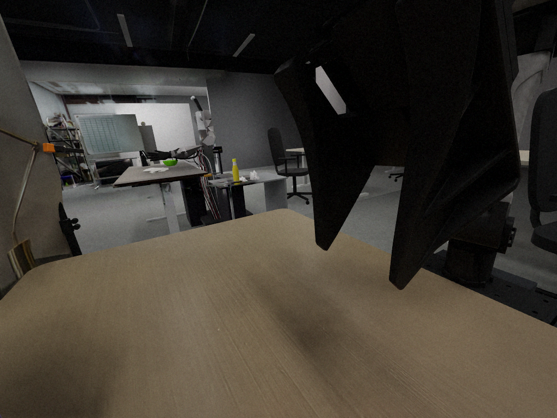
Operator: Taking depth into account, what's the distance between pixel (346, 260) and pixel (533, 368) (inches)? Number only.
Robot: 10.6
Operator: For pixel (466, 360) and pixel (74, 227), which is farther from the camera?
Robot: pixel (74, 227)
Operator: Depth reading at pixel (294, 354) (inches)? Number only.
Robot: 10.8
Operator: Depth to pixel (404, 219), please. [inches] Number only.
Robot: 4.1
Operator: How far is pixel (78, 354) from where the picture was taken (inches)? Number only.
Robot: 11.6
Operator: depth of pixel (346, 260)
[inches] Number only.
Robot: 18.4
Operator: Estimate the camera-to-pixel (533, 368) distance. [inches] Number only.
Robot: 9.5
